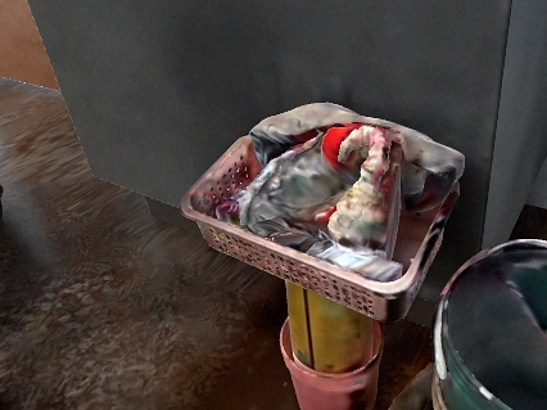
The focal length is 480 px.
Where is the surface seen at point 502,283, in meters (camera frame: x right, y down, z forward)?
(0.212, 0.072, 0.441)

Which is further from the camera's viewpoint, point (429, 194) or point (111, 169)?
point (111, 169)

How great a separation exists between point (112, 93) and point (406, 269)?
1.779 ft

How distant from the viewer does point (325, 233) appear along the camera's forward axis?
0.448 metres

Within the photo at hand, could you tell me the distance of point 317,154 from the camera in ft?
1.481

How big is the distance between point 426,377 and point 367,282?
316 mm

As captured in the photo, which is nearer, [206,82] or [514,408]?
[514,408]

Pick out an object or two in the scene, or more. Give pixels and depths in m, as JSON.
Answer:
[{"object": "pink container", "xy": [319, 391], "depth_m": 0.589}, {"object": "pink plastic basket", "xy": [385, 307], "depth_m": 0.407}]

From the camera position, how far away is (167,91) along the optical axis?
2.226ft

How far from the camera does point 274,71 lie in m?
0.540

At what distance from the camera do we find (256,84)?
56.8 centimetres

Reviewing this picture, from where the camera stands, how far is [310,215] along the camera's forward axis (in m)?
0.458

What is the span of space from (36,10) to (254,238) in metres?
0.585

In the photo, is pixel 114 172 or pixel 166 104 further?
pixel 114 172

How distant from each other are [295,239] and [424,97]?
18.3 cm

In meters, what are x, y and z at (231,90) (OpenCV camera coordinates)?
(-0.051, -0.143, 0.599)

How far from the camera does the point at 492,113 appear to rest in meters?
0.413

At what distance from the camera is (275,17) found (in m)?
0.499
